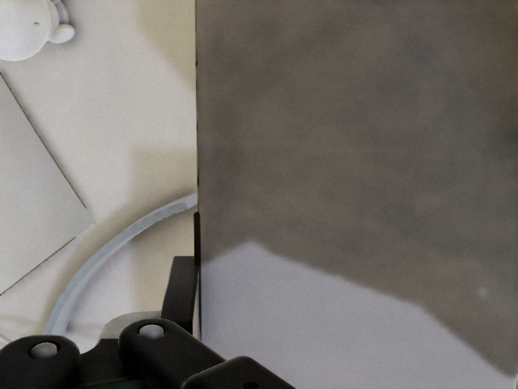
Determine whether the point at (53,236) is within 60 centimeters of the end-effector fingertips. Yes.
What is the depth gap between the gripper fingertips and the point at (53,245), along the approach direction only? 25.9 centimeters.
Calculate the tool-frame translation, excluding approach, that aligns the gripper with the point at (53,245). Left by 16.7 centimeters; down by 9.3 centimeters.
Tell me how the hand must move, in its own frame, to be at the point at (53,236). Left by 16.6 centimeters; down by 8.6 centimeters; forward by 25.9 centimeters.
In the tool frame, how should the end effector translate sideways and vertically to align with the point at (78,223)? Left by 14.6 centimeters; down by 7.4 centimeters.
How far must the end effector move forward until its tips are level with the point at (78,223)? 25.3 centimeters.
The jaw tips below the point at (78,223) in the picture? Yes.
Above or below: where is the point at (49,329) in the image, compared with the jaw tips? Below.
